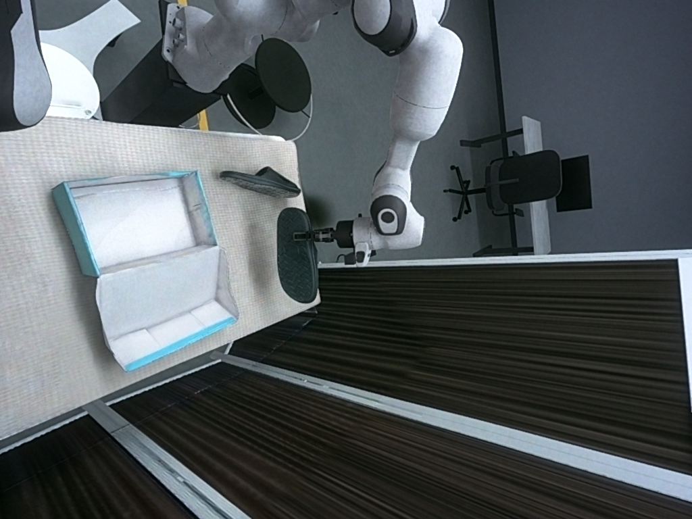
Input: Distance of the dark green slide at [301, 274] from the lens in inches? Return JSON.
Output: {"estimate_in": 38.7}
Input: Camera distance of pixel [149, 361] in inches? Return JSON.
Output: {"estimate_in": 31.0}
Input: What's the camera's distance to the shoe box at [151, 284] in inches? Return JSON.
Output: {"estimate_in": 31.9}
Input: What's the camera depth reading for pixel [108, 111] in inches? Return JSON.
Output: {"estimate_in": 49.9}
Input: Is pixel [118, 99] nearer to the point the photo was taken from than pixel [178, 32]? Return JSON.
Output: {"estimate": false}
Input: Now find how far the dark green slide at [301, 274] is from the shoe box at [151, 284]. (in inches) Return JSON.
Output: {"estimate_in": 14.5}
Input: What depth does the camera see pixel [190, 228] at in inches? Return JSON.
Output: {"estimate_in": 37.6}
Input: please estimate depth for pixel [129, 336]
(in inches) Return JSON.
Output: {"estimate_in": 32.4}
